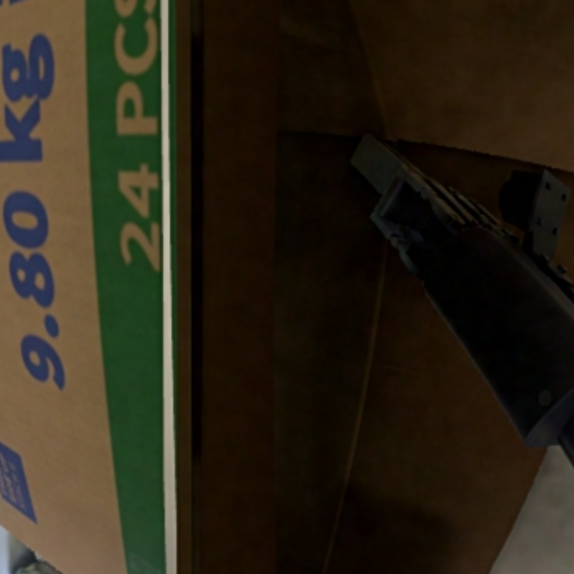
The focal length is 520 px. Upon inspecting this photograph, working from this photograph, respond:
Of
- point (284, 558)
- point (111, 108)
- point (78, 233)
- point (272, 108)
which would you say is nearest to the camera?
point (272, 108)

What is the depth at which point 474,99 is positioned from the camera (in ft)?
0.846

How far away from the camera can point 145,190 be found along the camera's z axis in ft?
0.479

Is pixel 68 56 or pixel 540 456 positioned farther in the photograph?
pixel 540 456

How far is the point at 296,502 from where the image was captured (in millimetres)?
430

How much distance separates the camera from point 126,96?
14.0 cm

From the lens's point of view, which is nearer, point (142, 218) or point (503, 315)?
point (142, 218)

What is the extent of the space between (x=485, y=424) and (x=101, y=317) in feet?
0.916

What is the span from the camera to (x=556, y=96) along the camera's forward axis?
0.752 feet

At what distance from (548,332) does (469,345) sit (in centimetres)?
3.5

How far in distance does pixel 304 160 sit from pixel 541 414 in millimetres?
241

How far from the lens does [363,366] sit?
368mm

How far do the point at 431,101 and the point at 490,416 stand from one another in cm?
20.9

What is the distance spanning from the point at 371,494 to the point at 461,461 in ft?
0.269

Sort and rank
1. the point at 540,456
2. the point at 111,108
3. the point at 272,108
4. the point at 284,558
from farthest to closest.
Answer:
the point at 284,558 > the point at 540,456 > the point at 111,108 > the point at 272,108

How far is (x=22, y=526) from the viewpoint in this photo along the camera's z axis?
0.260 m

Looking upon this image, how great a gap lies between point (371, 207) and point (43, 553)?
30.1 cm

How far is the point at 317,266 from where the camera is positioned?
1.196 ft

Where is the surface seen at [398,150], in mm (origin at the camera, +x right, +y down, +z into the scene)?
(71, -86, 317)

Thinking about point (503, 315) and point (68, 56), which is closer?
point (68, 56)

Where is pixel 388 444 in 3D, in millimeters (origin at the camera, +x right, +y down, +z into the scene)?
(79, 116, 375)

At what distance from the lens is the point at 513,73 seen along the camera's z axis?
230 mm

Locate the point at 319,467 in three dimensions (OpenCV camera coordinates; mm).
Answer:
(29, 147, 409)
